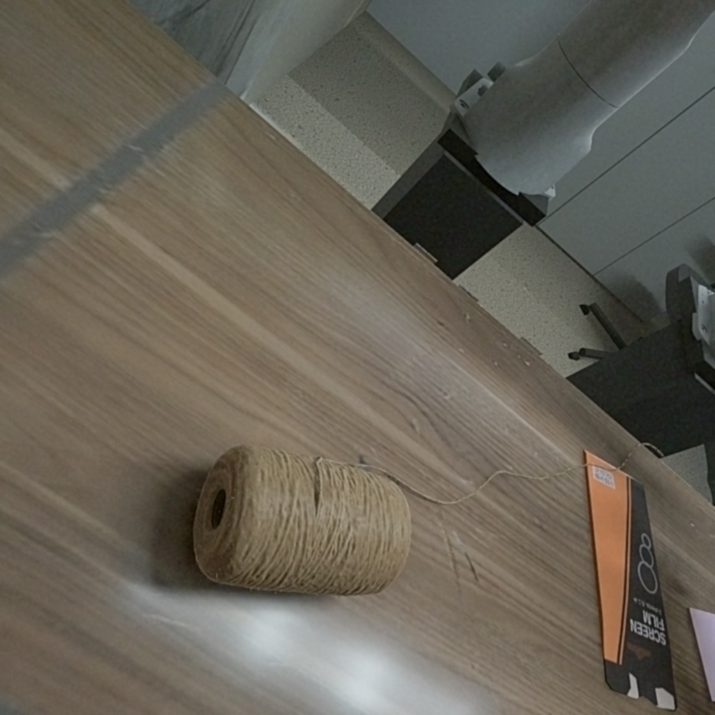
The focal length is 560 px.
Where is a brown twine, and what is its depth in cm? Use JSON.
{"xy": [243, 547], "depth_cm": 26.6}
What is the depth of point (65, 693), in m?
0.254
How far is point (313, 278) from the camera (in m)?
0.464
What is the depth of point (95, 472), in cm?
30.3
